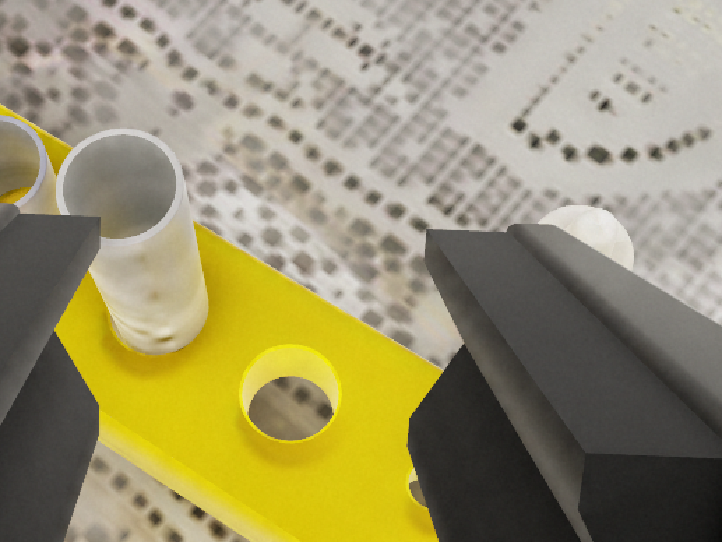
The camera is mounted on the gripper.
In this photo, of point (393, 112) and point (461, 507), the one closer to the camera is point (461, 507).
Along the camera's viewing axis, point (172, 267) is 162 mm out.
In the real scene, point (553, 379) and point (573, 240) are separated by 36 mm, point to point.
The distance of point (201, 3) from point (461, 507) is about 208 mm.
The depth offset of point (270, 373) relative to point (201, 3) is -70 mm.
